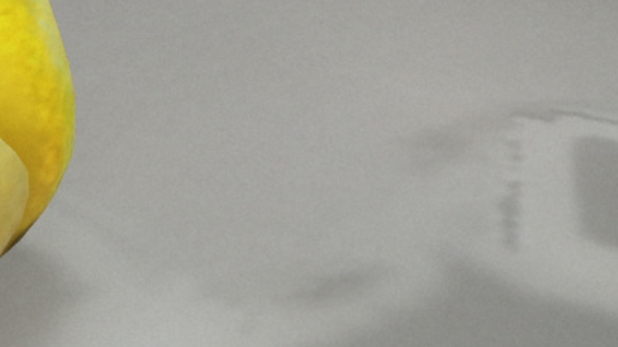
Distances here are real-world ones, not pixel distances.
The Euclidean distance from the spot at (21, 135) to the spot at (30, 3) measures 2.0 centimeters.
The camera is separated from the spot at (32, 132) by 15.5 centimeters.
In this image, the depth of the spot at (35, 92) is roughly 15.5 centimeters.
